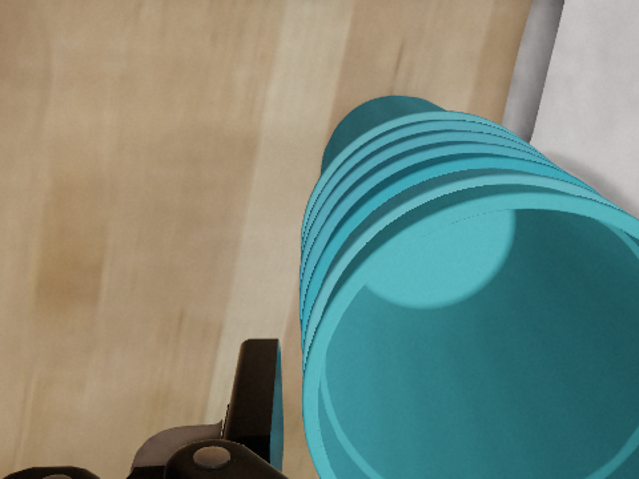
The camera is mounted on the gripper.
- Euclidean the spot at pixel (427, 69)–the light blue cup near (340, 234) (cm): 18.6
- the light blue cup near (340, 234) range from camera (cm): 17.7
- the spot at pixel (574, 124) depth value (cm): 33.7
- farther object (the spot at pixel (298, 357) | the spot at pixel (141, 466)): spot at pixel (298, 357)
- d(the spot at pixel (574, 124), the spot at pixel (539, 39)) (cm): 3.6
